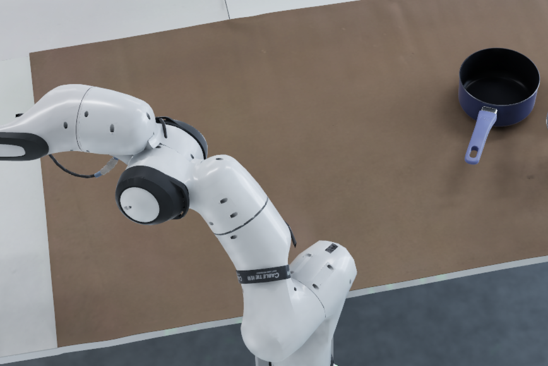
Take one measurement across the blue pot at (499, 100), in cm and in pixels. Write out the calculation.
Actual span ~ 15.4 cm
Opposite edges: (460, 106), (533, 106)
Span in pixels = 533 - 460 = 73 px
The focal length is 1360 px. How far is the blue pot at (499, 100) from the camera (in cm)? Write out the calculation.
Distance from the camera = focal length * actual span / span in pixels = 1360 * 15.4 / 73 = 286.9 cm
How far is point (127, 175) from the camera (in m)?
2.203
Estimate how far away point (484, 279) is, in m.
3.578
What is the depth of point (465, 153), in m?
2.862
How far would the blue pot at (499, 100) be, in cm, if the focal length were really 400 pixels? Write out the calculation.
Distance from the camera = focal length * actual span / span in pixels = 400 * 15.4 / 73 = 84.4 cm
